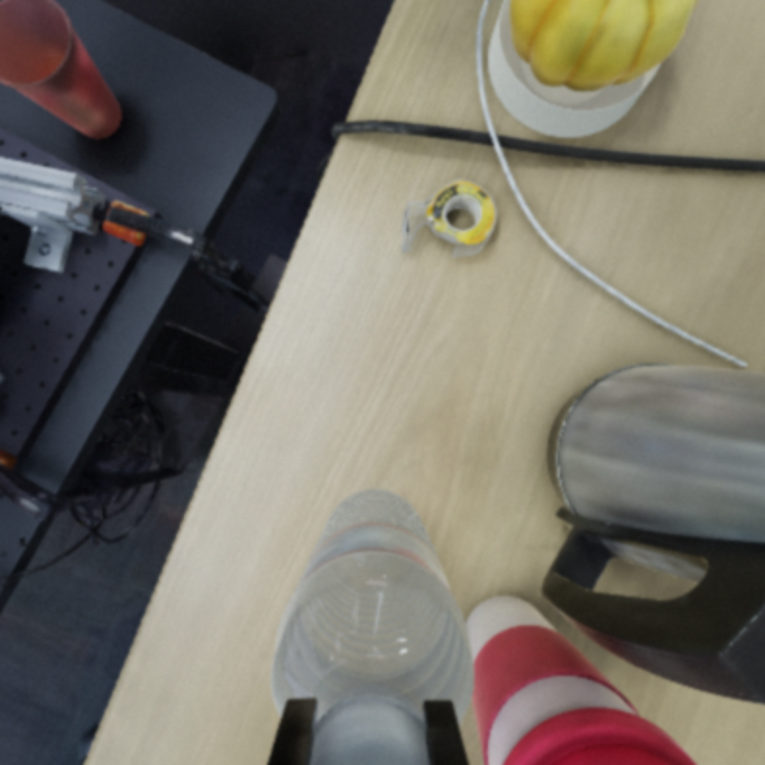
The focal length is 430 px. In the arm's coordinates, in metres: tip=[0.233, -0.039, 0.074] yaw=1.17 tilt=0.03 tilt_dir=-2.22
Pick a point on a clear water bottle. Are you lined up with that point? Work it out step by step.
Clear water bottle: pixel (378, 640)
Spot straight below the gripper: (380, 536)
Gap right in the picture ≈ 0.002 m
Gap up in the picture ≈ 0.017 m, ignoring height (the point only appears below the landing spot because of the viewpoint)
Picture right, in the arm's axes = (cos(yaw), sin(yaw)) = (cos(1.17), sin(1.17)) = (0.390, 0.921)
Picture up, in the arm's axes = (-sin(yaw), cos(yaw)) = (-0.921, 0.390)
Move = gap right × picture right + gap up × picture up = 0.002 × (0.390, 0.921) + 0.017 × (-0.921, 0.390) = (-0.015, 0.008) m
Target = tip + move = (0.233, -0.039) + (-0.015, 0.008) = (0.218, -0.031) m
Distance to move = √((-0.015)² + 0.008²) = 0.017 m
Lined up (within 0.02 m)? 0.017 < 0.02, so yes
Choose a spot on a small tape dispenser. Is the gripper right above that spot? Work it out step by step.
Small tape dispenser: pixel (459, 194)
Spot straight below the gripper: (380, 536)
Gap right in the picture ≈ 0.062 m
Gap up in the picture ≈ 0.250 m
Picture right, in the arm's axes = (cos(yaw), sin(yaw)) = (cos(1.17), sin(1.17)) = (0.390, 0.921)
Picture up, in the arm's axes = (-sin(yaw), cos(yaw)) = (-0.921, 0.390)
Move = gap right × picture right + gap up × picture up = 0.062 × (0.390, 0.921) + 0.250 × (-0.921, 0.390) = (-0.206, 0.155) m
Target = tip + move = (0.233, -0.039) + (-0.206, 0.155) = (0.027, 0.116) m
Distance to move = √((-0.206)² + 0.155²) = 0.258 m
Lined up (within 0.02 m)? 0.258 ≥ 0.02, so no
